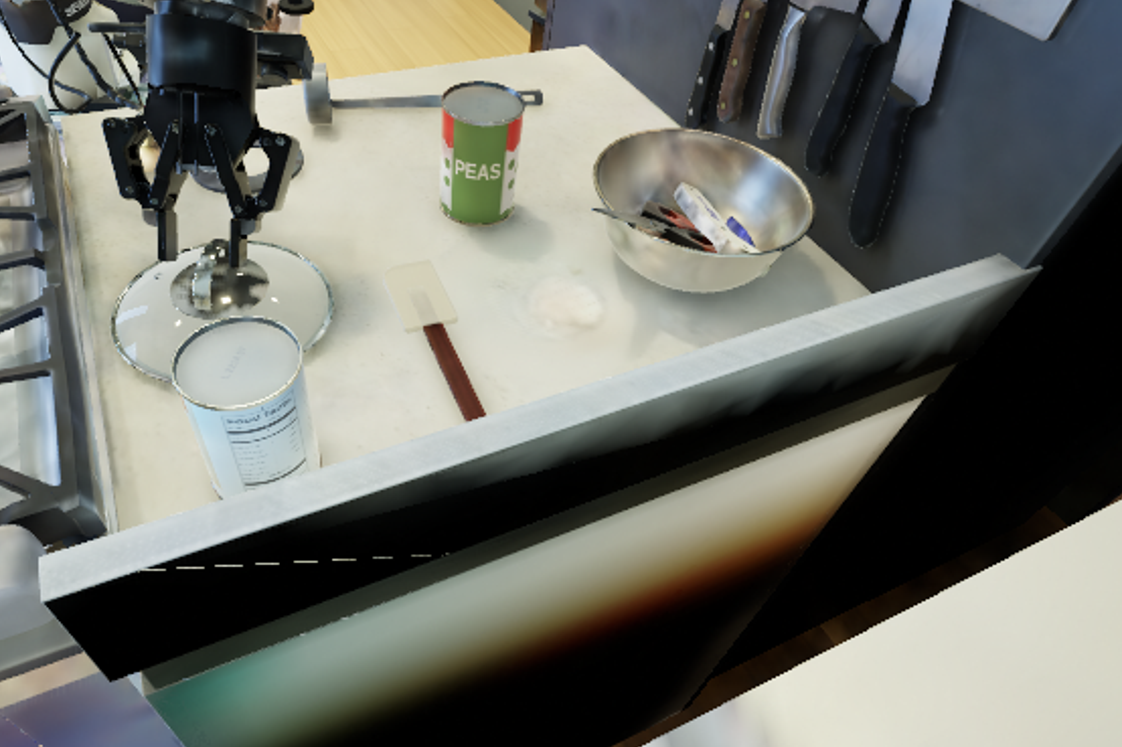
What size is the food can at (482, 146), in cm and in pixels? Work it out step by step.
Real size ≈ 13.4 cm
Opposite edges: (481, 226), (484, 81)
Size in pixels = √((484 - 481)² + (226 - 81)²) = 145 px
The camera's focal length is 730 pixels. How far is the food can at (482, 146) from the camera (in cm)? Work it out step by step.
Distance = focal length · real size / size in pixels = 730 · 13.4 / 145 = 67.5 cm
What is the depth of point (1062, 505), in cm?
160.9
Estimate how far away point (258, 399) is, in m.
0.41
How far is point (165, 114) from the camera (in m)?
0.53
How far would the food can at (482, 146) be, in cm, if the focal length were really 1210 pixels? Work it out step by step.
Distance = focal length · real size / size in pixels = 1210 · 13.4 / 145 = 111.8 cm
